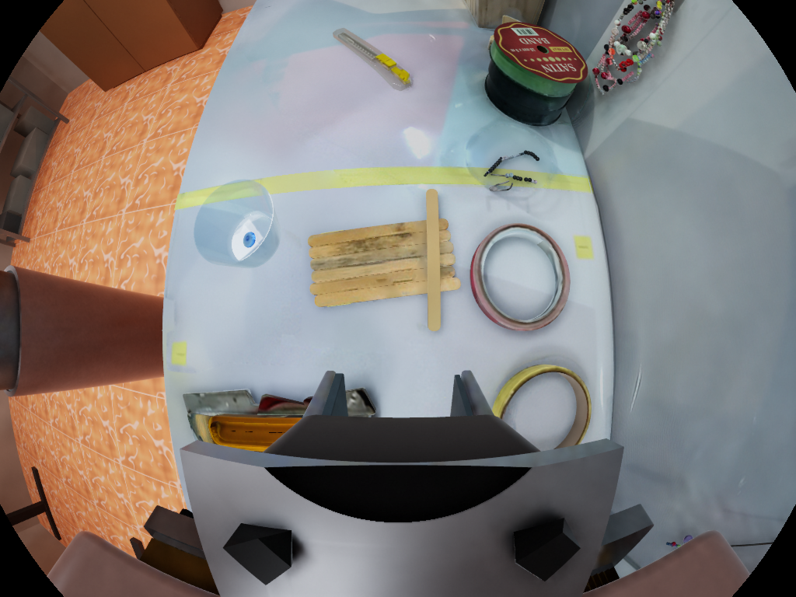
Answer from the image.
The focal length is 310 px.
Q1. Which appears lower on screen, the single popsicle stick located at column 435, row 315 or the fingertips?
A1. the fingertips

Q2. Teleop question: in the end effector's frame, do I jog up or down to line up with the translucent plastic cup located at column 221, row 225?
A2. up

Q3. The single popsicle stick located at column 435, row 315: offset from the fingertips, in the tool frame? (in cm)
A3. 2.8 cm right, then 1.1 cm down, then 11.6 cm forward

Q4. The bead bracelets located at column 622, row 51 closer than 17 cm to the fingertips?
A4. no

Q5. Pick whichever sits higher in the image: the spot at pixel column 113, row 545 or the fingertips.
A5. the fingertips

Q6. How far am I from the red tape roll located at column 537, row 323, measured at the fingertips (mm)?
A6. 150 mm

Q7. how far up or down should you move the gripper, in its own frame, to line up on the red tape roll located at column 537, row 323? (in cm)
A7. 1.5 cm down

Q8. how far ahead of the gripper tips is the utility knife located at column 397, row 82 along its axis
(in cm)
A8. 20.3 cm

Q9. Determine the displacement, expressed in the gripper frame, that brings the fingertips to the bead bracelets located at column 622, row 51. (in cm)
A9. 16.3 cm right, then 20.2 cm up, then 8.2 cm forward

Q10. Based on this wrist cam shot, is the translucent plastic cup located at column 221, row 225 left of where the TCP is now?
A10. yes

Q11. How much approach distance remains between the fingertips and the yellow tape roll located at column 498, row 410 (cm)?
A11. 7.8 cm

